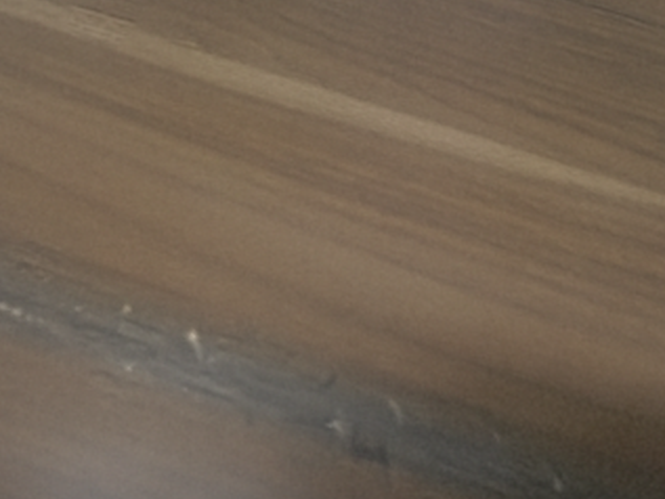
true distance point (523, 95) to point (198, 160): 11.2 cm
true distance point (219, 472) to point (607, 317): 11.4 cm
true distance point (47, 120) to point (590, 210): 17.5 cm
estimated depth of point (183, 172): 14.4 cm
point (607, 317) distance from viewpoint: 12.0 cm
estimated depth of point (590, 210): 13.8 cm
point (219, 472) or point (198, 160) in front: Point (219, 472)
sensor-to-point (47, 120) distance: 15.4 cm
